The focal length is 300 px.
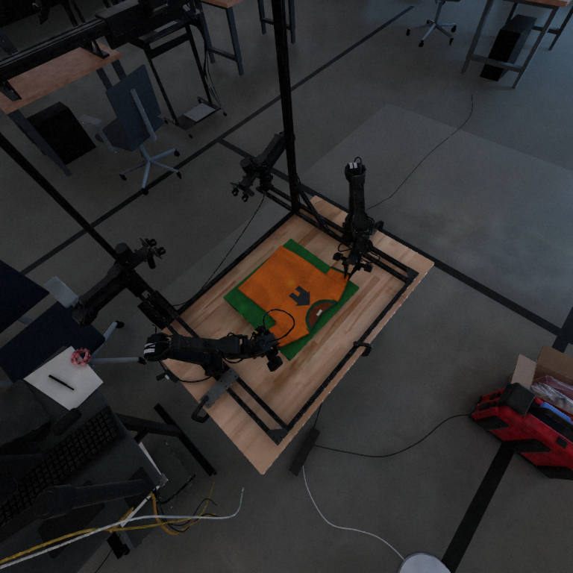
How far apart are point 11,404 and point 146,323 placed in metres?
1.184

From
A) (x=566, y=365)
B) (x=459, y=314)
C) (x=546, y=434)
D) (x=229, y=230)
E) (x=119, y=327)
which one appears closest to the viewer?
(x=546, y=434)

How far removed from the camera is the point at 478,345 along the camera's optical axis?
6.733 feet

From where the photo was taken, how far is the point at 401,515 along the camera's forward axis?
1634 millimetres

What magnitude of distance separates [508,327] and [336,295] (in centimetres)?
156.0

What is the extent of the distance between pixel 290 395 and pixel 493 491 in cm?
139.8

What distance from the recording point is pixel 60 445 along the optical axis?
1.027m

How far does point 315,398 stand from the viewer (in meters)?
1.187

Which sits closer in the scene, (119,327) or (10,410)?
(10,410)

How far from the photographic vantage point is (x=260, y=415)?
3.913 ft

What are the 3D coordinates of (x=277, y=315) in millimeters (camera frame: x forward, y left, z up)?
(1311, 38, -127)

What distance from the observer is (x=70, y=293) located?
5.311 ft

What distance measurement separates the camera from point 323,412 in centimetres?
192.0

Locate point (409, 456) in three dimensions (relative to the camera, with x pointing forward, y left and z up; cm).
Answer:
(176.4, -72.9, -101.3)

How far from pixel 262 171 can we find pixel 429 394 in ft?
5.674

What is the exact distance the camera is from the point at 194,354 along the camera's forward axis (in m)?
1.081

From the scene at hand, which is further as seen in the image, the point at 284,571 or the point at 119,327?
the point at 119,327
